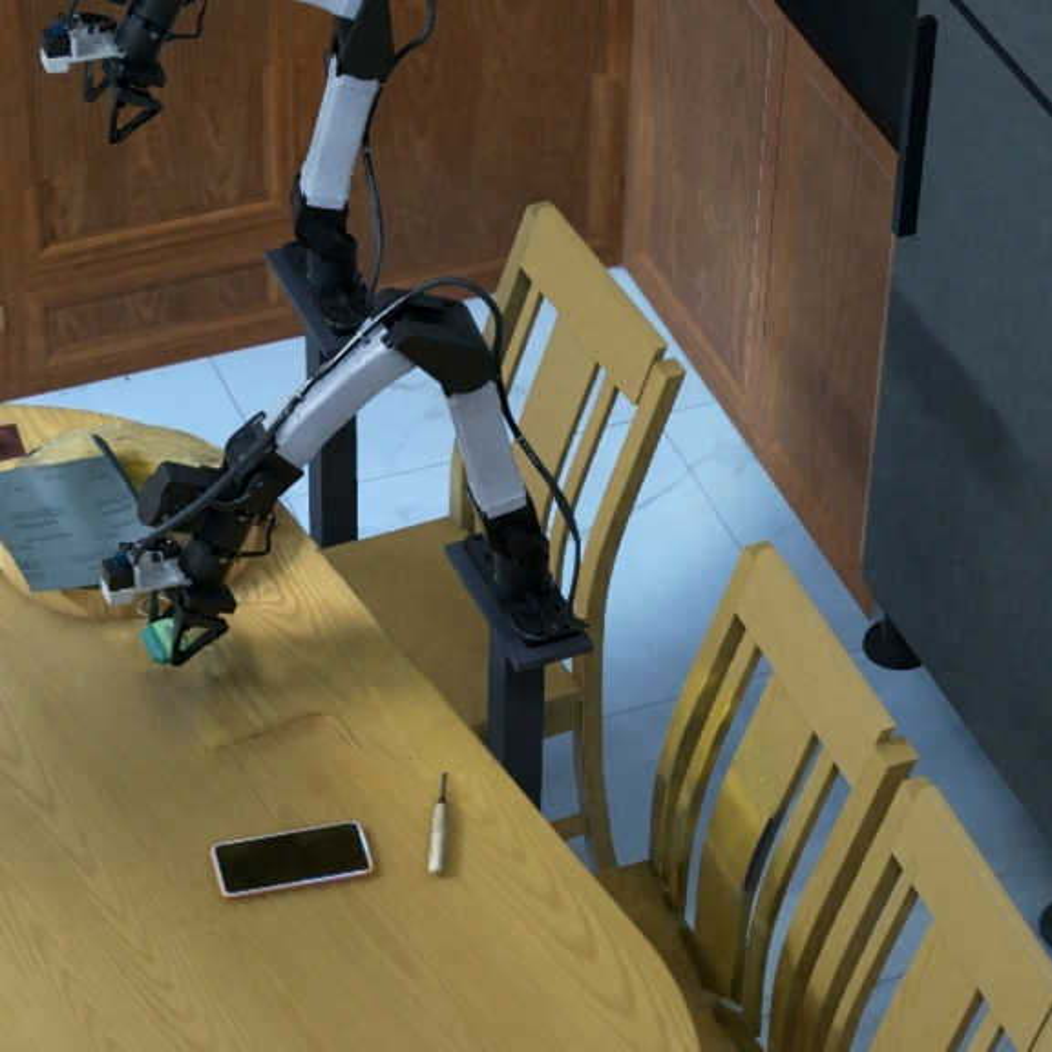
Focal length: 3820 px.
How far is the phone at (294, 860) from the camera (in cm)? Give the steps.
Actual size ≈ 16.5 cm
Opposite edges: (215, 873), (368, 848)
Size in the image = √((368 - 215)² + (873 - 848)²) = 155 px
Distance = focal length · actual size / size in the image = 3820 · 16.5 / 155 = 406.6 cm
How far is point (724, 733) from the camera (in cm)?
435.5
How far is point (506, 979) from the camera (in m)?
3.972
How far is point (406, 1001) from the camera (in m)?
3.942
